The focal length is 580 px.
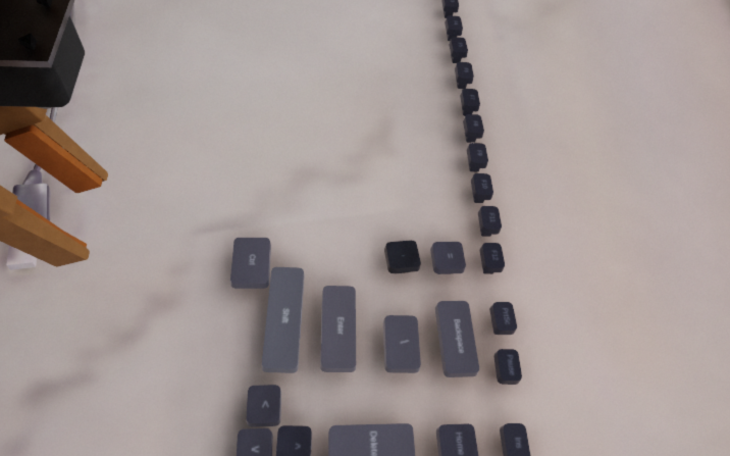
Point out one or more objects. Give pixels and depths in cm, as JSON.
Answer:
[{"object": "delete keycap", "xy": [347, 448], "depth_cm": 23.0}, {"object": "enter keycap", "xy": [331, 356], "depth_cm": 25.0}, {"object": "backspace keycap", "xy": [456, 349], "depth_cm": 25.7}, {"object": "home keycap", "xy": [459, 437], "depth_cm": 23.6}]

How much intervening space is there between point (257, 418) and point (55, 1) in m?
0.16

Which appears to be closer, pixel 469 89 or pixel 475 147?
pixel 475 147

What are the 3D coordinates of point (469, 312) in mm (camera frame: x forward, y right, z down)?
(267, 48, 39)

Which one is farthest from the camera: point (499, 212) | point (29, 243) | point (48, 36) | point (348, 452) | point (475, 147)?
point (475, 147)

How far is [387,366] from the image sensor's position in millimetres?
249

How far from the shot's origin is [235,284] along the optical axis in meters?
0.27

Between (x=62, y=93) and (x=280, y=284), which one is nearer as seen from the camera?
(x=62, y=93)

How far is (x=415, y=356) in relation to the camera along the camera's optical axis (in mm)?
253

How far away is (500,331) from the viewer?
264 mm

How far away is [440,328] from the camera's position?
0.26 m

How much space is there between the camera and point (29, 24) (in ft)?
0.48

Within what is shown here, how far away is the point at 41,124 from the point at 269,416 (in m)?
0.14

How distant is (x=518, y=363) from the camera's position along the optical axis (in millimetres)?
255

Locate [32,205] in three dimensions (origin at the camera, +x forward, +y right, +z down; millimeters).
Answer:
(280, -160, -11)

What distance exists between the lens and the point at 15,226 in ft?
0.61

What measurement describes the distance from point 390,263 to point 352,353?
0.05m

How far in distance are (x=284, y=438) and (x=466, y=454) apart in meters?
0.07
